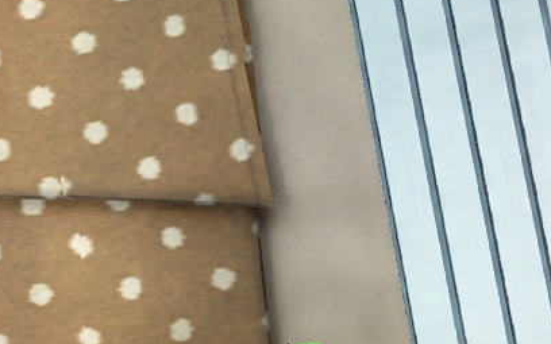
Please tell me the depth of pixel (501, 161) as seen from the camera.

15.0 in

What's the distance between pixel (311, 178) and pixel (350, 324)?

2.3 in

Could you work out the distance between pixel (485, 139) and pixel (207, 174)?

8.8 in

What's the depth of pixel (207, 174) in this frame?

8.8 in

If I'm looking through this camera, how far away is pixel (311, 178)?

9.3 in

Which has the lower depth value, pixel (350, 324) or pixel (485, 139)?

pixel (350, 324)

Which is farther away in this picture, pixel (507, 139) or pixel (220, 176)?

pixel (507, 139)

